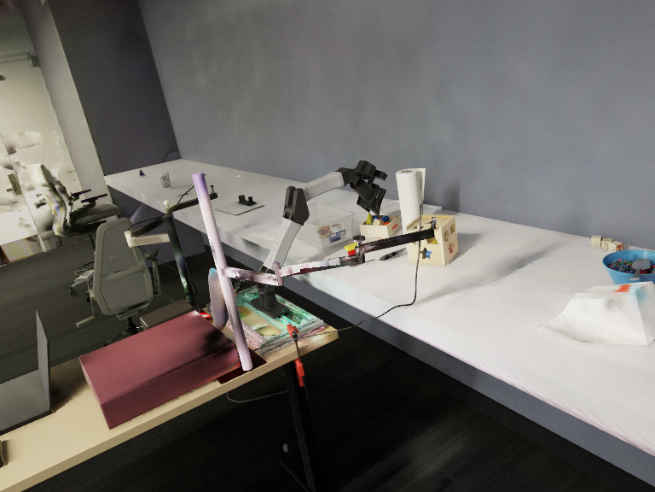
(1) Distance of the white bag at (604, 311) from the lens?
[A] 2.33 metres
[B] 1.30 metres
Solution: B
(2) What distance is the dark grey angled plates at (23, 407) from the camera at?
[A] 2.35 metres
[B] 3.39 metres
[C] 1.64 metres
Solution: C
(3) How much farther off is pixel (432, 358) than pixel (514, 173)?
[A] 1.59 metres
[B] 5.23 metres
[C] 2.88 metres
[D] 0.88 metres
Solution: D
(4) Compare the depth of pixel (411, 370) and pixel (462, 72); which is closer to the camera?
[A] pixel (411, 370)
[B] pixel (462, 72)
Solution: B
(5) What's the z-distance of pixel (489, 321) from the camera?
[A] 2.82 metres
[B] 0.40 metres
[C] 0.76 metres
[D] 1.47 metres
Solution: D
